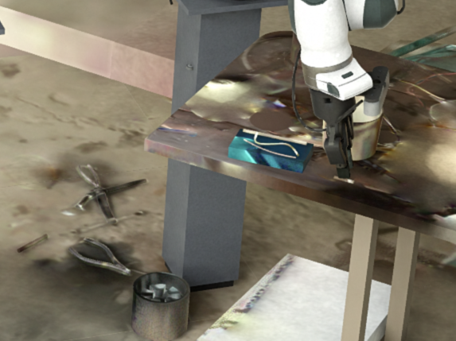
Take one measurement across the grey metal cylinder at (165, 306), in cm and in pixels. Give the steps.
Physical span ~ 12.0 cm
Opposite edges: (132, 304), (188, 308)
Span in the image = sqrt((188 - 132)**2 + (308 - 304)**2) = 56 px
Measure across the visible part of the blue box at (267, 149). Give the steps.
Physical span ~ 14.3 cm
Opposite edges: (231, 142), (310, 159)
Span in the image = sqrt((310 - 231)**2 + (159 - 142)**2) = 81 px
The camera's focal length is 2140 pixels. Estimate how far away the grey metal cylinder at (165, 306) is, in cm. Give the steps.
Depth = focal length * physical span / span in the image = 2140 * 12.0 / 56 = 458.6 cm
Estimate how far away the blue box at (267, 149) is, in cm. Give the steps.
Depth = focal length * physical span / span in the image = 2140 * 14.3 / 81 = 377.8 cm
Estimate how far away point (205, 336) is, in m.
4.272
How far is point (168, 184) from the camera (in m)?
4.681
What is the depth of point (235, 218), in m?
4.631
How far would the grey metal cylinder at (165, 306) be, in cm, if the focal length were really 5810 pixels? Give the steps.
Depth = focal length * physical span / span in the image = 5810 * 12.0 / 56 = 1245.0 cm
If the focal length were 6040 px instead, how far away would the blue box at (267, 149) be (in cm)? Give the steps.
Depth = focal length * physical span / span in the image = 6040 * 14.3 / 81 = 1066.3 cm
